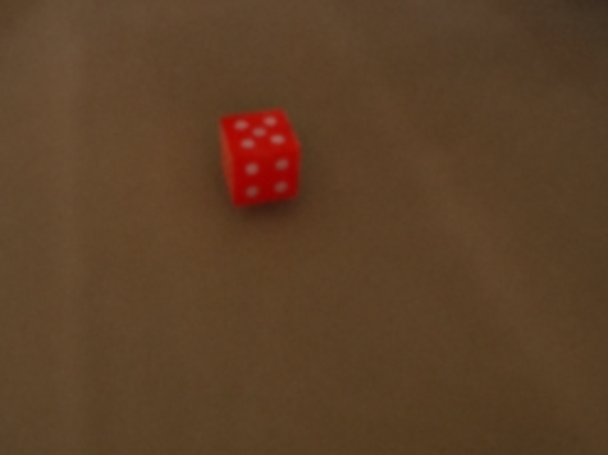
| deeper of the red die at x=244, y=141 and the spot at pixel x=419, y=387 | The red die at x=244, y=141 |
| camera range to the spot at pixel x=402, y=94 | 18.4cm |
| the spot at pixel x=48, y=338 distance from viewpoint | 12.0cm |
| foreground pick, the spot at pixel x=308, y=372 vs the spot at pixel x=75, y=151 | The spot at pixel x=308, y=372 |
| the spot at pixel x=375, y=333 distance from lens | 12.6cm |
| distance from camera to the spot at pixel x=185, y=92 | 17.9cm |
